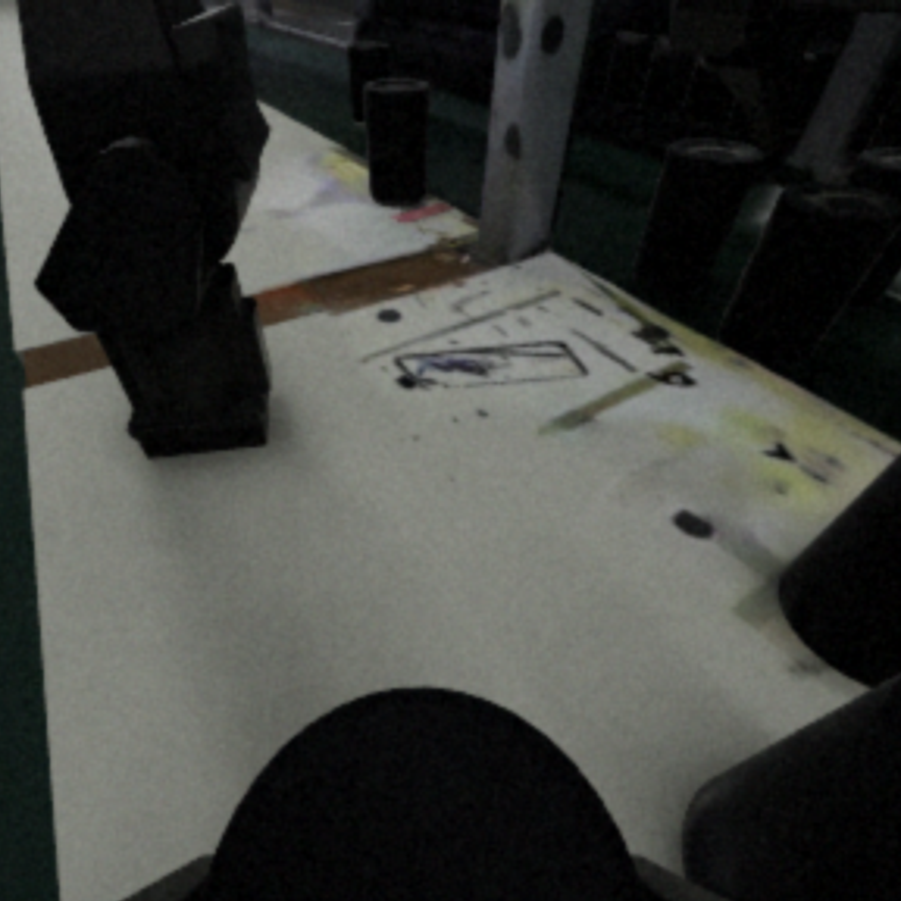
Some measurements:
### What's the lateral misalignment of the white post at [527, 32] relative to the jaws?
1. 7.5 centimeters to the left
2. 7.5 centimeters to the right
2

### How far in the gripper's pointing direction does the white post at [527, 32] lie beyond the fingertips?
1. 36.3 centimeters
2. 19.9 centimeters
2

